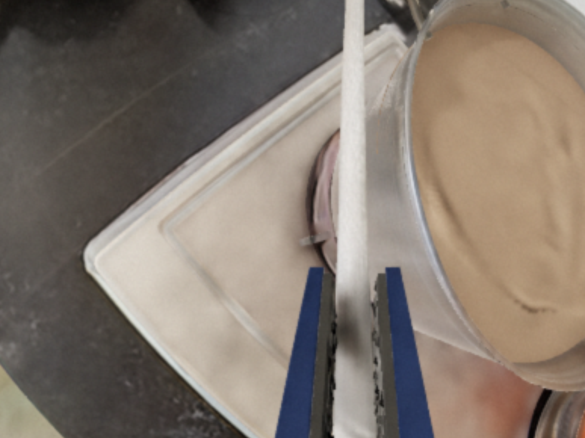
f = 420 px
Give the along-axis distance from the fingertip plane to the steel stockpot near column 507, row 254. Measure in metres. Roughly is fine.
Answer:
0.11 m
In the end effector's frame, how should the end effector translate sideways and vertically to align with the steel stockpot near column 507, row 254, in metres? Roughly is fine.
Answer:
Right by 0.09 m, then down by 0.07 m
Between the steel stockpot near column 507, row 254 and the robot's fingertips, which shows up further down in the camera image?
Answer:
The robot's fingertips
